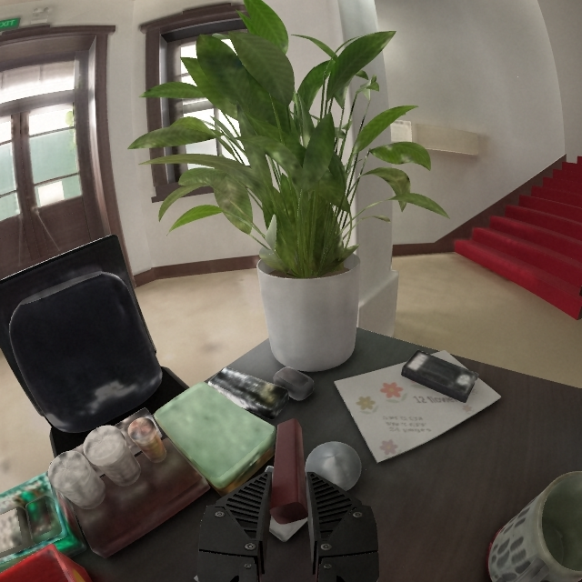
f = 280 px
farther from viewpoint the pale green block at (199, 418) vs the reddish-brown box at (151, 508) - The pale green block.
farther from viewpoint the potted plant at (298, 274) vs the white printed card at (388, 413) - The potted plant.
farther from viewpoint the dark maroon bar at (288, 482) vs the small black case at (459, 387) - The small black case.
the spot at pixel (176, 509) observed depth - 21.6 centimetres.
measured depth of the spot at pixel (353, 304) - 40.5 centimetres.
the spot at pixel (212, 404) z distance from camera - 32.3 centimetres.
